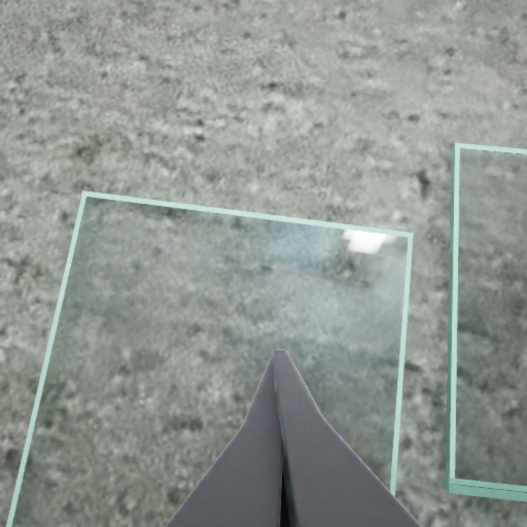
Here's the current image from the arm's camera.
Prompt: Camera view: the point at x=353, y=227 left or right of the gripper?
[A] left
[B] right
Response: B

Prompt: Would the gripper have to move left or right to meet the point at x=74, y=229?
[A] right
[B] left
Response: B

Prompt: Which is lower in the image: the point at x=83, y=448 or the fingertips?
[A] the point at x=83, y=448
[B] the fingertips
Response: A

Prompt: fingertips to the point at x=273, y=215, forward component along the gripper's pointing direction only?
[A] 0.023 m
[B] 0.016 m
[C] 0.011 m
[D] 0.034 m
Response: D

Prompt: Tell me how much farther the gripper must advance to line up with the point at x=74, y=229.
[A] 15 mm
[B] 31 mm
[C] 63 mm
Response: B

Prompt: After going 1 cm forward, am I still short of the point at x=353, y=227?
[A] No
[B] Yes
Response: B

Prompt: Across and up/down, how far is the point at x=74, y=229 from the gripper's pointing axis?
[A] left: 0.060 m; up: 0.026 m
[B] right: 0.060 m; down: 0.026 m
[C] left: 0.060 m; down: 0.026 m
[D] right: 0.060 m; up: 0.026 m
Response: A

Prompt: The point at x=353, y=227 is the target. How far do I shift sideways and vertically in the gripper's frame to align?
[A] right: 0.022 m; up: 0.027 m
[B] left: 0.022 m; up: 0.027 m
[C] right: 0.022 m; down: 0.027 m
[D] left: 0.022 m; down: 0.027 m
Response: A

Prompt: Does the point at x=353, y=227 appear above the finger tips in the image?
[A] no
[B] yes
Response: B

